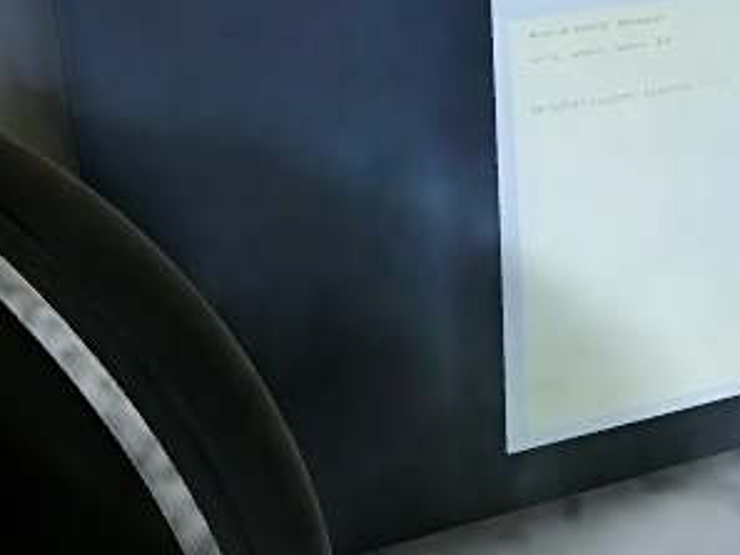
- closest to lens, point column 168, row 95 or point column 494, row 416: Point column 168, row 95.
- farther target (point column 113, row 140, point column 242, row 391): Point column 113, row 140.
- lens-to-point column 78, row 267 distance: 144 mm.
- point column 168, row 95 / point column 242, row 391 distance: 62 mm.
